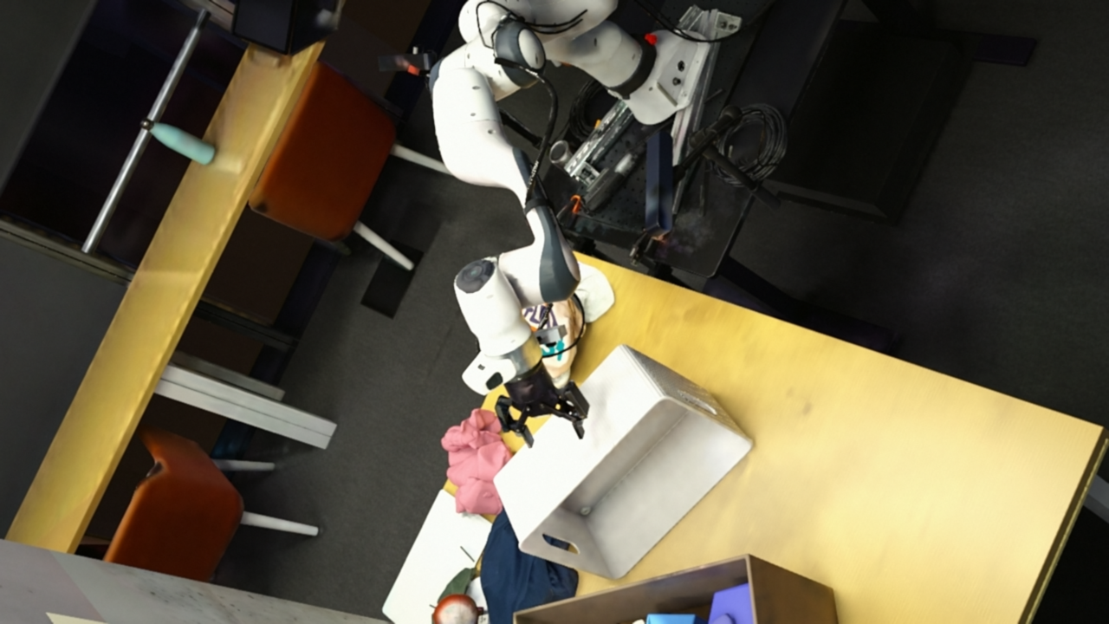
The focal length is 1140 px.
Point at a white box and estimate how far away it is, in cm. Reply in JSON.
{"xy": [563, 489], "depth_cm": 194.6}
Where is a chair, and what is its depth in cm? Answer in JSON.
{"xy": [175, 510], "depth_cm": 348.4}
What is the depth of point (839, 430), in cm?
196.7
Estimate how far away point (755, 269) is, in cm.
314.0
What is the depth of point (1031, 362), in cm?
254.7
